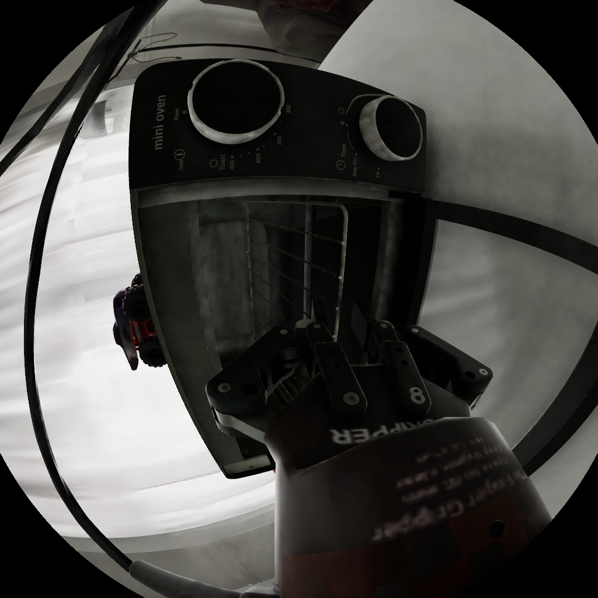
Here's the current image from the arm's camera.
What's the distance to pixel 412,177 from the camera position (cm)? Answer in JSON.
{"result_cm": 13.3}
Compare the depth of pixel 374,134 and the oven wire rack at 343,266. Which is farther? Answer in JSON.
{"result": "oven wire rack at 343,266"}
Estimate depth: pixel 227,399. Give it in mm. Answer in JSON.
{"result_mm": 76}
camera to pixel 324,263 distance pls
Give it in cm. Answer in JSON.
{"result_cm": 27.4}
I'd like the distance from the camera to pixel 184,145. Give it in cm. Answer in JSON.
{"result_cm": 8.1}
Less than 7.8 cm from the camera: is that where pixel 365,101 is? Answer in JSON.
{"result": false}
